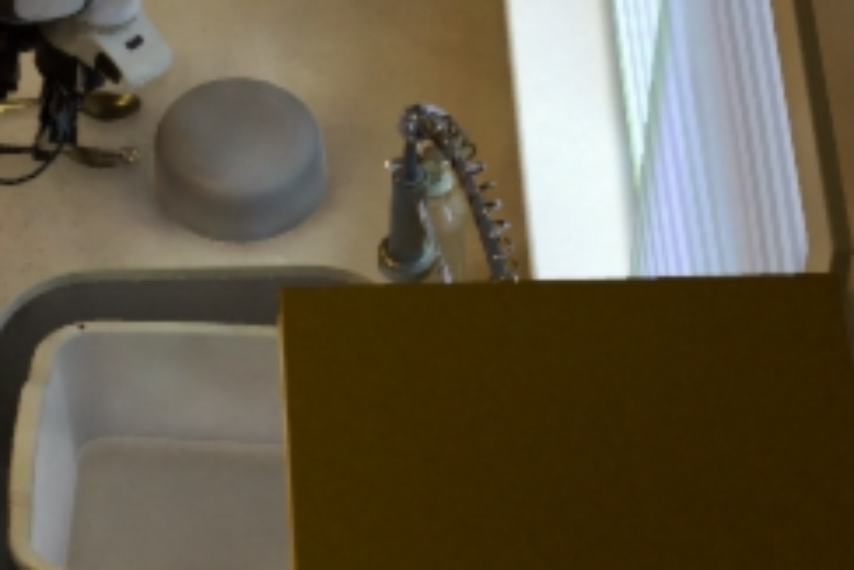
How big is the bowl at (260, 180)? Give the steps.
Real size ≈ 16.9 cm
Edges: (151, 159), (325, 159)
Size in the image = 325 − 151 = 174 px
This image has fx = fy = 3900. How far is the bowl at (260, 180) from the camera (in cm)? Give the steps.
Depth = focal length × real size ÷ size in the image = 3900 × 16.9 ÷ 174 = 378.8 cm
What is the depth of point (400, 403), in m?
2.136
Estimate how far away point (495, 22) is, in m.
4.013
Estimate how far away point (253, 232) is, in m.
3.797
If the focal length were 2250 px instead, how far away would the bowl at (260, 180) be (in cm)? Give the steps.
Depth = focal length × real size ÷ size in the image = 2250 × 16.9 ÷ 174 = 218.5 cm
